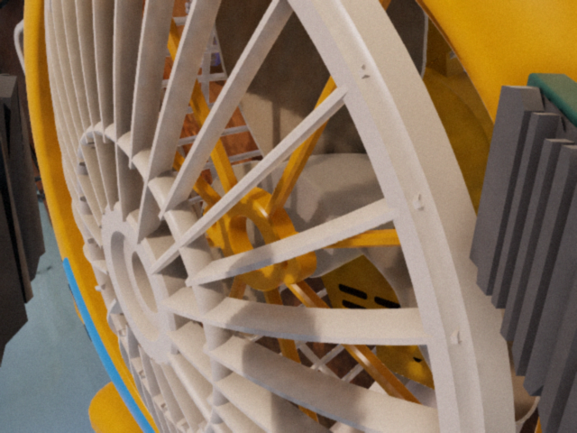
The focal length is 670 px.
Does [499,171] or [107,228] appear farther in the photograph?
[107,228]

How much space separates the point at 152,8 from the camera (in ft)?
0.39

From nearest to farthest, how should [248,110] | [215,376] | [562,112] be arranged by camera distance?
[562,112]
[215,376]
[248,110]

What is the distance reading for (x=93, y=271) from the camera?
0.840ft

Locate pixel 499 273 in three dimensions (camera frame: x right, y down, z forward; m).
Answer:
(0.023, 0.006, 0.073)

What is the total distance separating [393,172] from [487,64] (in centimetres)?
2.6

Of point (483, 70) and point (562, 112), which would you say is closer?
point (562, 112)

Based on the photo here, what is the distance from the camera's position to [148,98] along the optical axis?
0.427ft

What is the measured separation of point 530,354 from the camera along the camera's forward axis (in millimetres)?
67

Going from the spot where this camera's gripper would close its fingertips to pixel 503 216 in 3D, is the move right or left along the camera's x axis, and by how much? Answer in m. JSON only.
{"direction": "right", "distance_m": 0.026}

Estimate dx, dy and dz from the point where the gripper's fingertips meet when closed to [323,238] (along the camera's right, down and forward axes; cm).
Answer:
(0.8, 0.9, 1.7)

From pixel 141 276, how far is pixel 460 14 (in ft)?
0.34

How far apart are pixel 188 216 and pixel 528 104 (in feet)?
0.25

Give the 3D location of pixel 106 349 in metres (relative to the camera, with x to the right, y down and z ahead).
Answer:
(-0.069, 0.050, 0.255)

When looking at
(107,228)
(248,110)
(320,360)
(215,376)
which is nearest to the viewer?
(215,376)

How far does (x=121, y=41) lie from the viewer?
0.13 m

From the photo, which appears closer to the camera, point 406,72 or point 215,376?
point 406,72

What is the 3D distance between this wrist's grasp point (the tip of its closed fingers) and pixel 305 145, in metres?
0.08

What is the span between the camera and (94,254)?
19.2cm

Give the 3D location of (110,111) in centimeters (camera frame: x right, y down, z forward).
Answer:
(-3.9, -2.3, 14.6)

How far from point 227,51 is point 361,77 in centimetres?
11.9

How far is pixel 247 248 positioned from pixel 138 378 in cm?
5.1

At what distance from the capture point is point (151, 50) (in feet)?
0.41

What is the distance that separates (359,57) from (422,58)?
0.09m

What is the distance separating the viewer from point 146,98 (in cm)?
13.0

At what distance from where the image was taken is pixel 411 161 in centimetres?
8.6

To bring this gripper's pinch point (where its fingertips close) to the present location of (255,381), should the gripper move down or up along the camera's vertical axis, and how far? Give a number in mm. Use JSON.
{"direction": "down", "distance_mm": 35}
